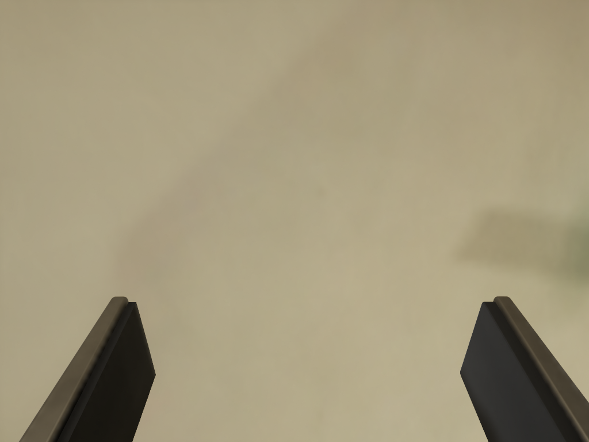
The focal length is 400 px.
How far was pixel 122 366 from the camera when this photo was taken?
0.094 m

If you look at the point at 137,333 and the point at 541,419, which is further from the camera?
the point at 137,333

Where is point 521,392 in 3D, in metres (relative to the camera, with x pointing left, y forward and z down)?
(-0.048, 0.085, 0.036)

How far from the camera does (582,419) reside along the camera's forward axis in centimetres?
7.4

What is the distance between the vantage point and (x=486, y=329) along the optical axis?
10.1 cm

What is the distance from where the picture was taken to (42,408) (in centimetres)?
7.6

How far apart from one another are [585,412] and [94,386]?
9.5cm

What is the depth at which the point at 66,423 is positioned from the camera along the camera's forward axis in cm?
7.5

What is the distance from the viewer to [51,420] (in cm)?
7.4

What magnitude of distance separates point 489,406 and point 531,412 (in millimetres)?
19

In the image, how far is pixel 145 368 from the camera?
10.9 centimetres

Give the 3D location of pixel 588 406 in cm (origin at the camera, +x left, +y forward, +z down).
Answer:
(-5.6, 7.7, 3.5)

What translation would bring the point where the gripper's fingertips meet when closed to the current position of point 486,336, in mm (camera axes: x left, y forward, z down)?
(-44, -10, -3)

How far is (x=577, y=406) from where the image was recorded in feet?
0.251

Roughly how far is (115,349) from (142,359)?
0.018 m

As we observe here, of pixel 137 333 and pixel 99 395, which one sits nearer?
pixel 99 395

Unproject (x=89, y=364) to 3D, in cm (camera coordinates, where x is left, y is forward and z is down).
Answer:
(4.3, 8.5, 3.0)

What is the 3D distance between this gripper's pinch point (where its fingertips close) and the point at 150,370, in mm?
46

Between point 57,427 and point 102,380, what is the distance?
0.012 m

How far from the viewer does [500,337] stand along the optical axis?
0.094 m

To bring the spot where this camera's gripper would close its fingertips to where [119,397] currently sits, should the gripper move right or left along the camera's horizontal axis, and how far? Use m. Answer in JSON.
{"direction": "left", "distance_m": 0.044}

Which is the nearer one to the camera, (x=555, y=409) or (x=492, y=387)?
(x=555, y=409)
